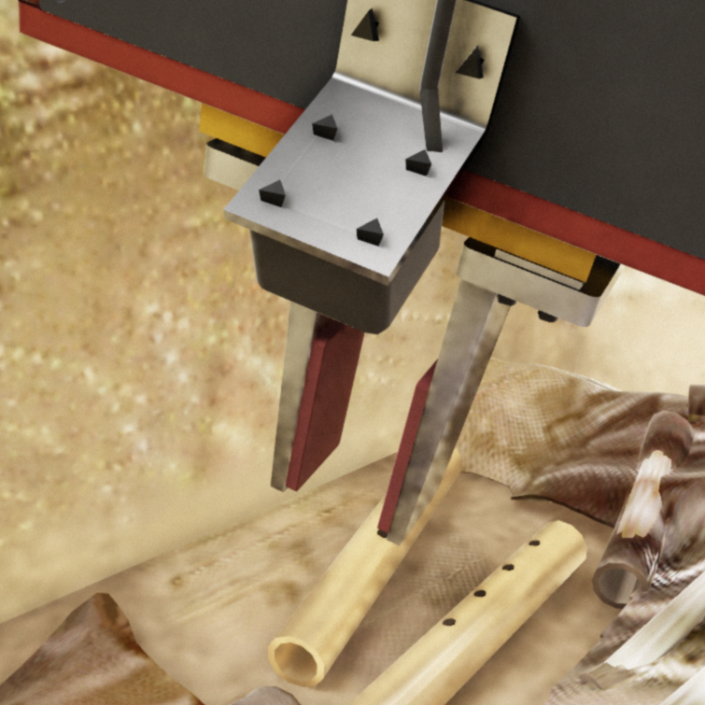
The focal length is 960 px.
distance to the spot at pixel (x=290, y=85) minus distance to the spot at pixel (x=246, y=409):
-113 millimetres
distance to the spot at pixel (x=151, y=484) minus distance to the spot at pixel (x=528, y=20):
119 millimetres
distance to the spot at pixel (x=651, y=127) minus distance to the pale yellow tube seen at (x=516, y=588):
-92 millimetres
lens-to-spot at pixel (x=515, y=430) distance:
321 millimetres
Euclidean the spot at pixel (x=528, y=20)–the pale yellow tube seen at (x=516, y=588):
142 millimetres
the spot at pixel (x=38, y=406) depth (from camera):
239 millimetres
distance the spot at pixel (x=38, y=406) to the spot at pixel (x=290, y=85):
113 millimetres
